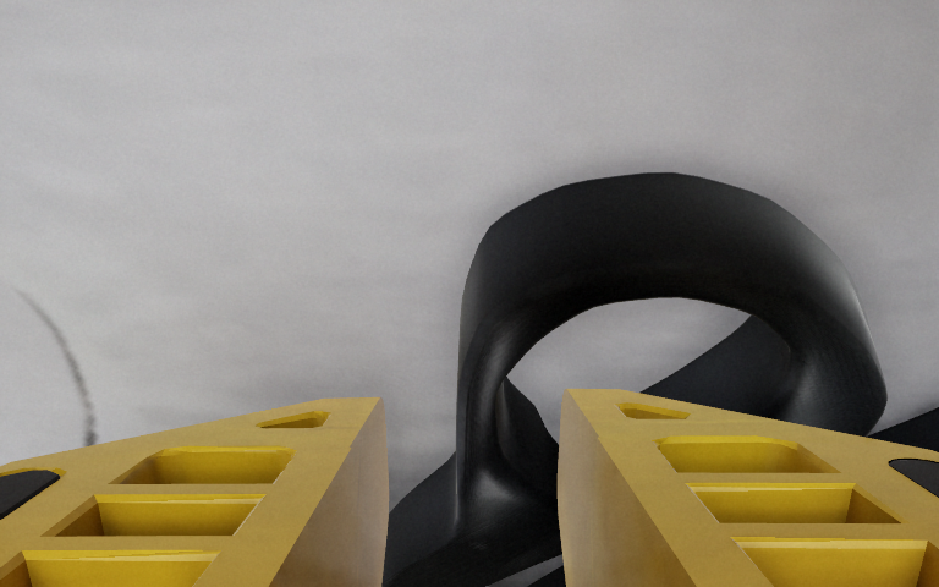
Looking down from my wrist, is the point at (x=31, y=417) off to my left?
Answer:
yes
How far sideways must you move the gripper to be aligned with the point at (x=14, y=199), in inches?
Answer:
Something like 1.7 in left.
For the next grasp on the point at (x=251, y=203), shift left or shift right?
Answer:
For the point at (x=251, y=203), it's left.
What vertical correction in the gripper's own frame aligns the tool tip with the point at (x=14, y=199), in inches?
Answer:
The gripper should go 1.0 in up.
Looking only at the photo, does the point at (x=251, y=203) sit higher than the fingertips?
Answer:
Yes.
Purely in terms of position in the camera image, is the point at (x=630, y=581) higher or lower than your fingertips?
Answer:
The point at (x=630, y=581) is lower in the camera image.
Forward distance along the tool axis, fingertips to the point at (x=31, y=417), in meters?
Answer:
About 0.016 m, forward only.
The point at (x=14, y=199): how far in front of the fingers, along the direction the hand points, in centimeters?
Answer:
Estimated 0.6 cm.
